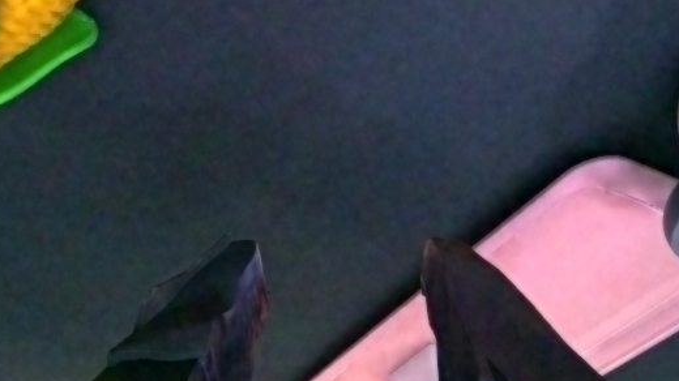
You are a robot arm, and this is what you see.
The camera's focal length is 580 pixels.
What's the 3D distance point 99,238 to point 491,324 in cm? Round it. Don't use digits. Eighteen centimetres
distance camera point 285,262
Report lengths in cm. Round it. Don't use digits. Twenty-four centimetres
Between point 285,262 and point 596,375, what's the distance in cm? Round it. Don't use digits. Eighteen centimetres
Please report the distance between the lens and point 99,238. Report lengths in cm. Round it. Don't use digits. Twenty-two centimetres
Checking: how far is point 277,127 from point 286,226 in cm? Round it. Don't use digits. Five centimetres
Work out whether point 674,192 or point 286,226 is the more distant one. Point 286,226
What's the depth of point 596,375 in this frame in cm? Round it. Don't use digits. Seven centimetres
